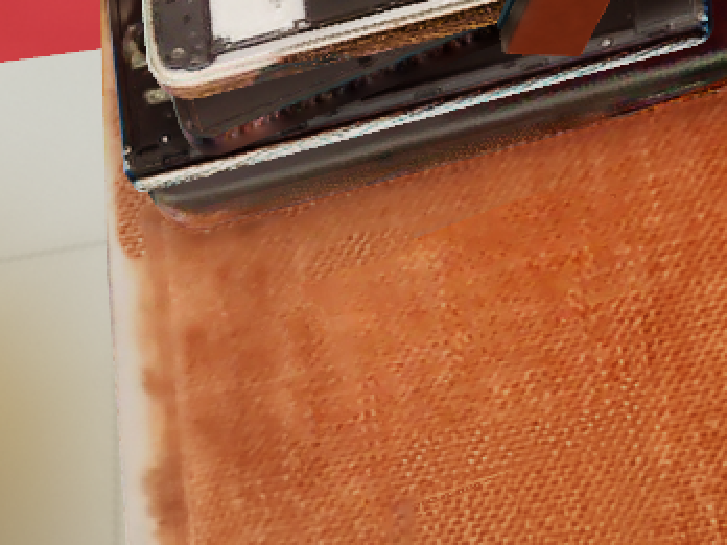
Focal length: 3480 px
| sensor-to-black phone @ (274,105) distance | 85 centimetres. |
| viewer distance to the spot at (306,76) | 85 centimetres. |
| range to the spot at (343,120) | 85 centimetres. |
